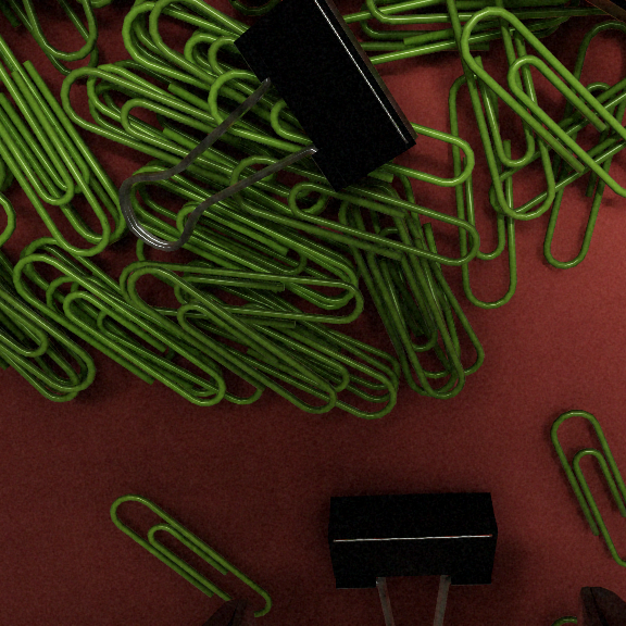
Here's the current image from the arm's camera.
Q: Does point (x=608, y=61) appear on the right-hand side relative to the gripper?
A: yes
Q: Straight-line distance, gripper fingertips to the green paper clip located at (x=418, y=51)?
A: about 7.4 cm
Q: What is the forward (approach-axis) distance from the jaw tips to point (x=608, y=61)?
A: about 2.3 cm
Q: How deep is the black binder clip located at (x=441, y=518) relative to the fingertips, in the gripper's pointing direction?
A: about 1.7 cm
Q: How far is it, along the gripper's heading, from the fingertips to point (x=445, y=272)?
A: about 2.3 cm
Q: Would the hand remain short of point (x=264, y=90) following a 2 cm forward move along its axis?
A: no
